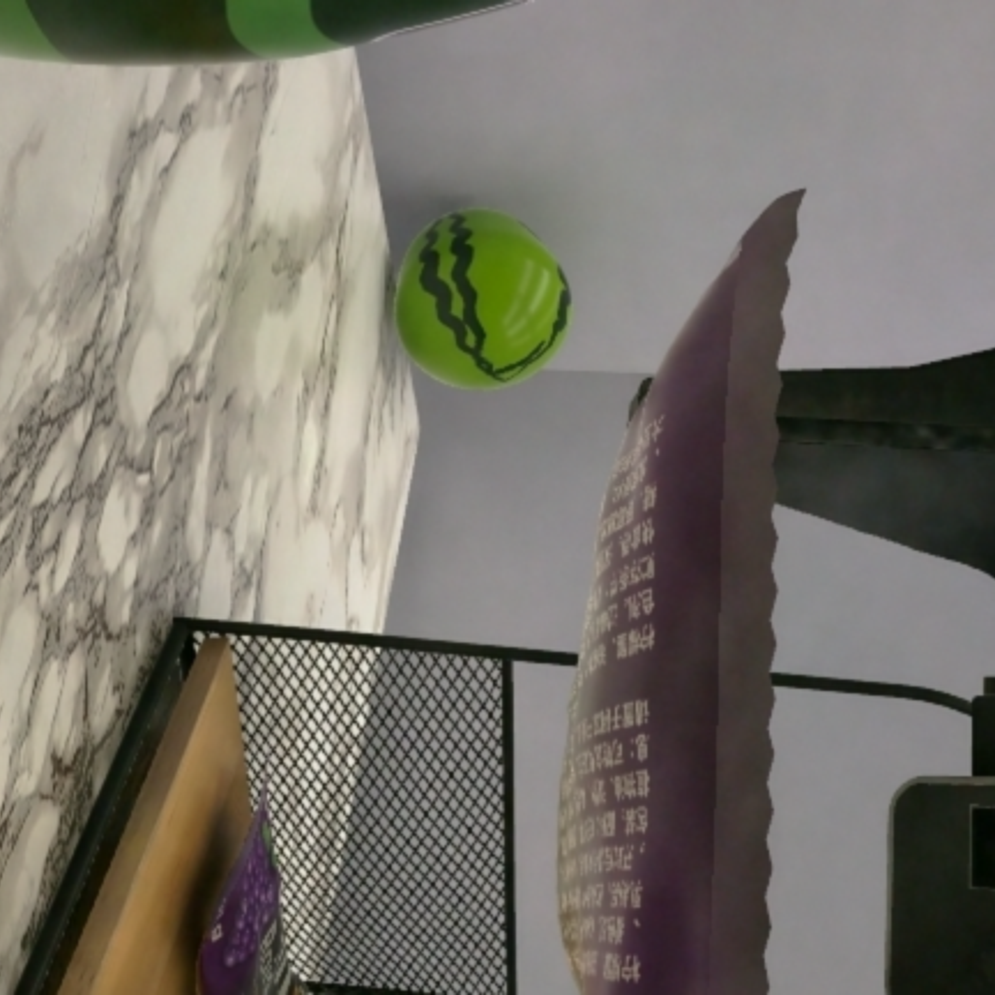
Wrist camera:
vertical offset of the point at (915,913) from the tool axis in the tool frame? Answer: down by 10.5 centimetres
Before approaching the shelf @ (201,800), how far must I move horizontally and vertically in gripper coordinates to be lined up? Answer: left by 9.0 centimetres, down by 17.2 centimetres
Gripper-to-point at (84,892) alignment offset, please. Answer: left by 11.2 centimetres, down by 17.7 centimetres
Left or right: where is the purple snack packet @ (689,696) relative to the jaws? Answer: right
